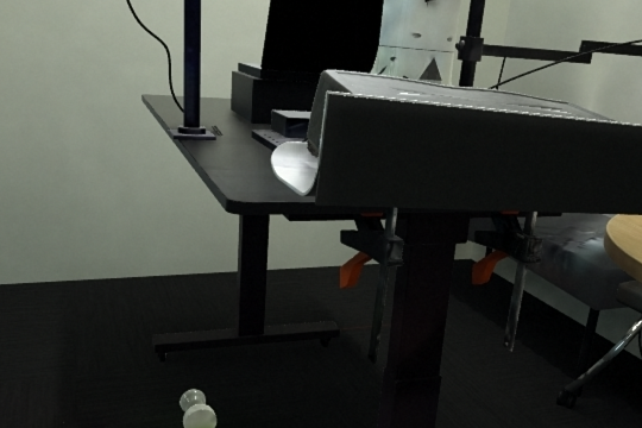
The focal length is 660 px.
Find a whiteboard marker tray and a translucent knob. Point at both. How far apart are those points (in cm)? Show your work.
Whiteboard marker tray: pixel (559, 151), depth ≈ 24.5 cm
Translucent knob: pixel (194, 420), depth ≈ 22.3 cm
Difference in the image plane ≈ 16.1 cm
Depth difference = 24.5 − 22.3 = 2.2 cm
Distance = √(difference in the image plane² + depth difference²) = √(16.1² + 2.2²) = 16.2 cm
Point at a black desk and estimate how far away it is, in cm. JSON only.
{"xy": [251, 175], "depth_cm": 89.1}
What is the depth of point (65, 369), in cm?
189.3
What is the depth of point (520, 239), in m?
0.889
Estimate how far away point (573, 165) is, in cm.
25.0
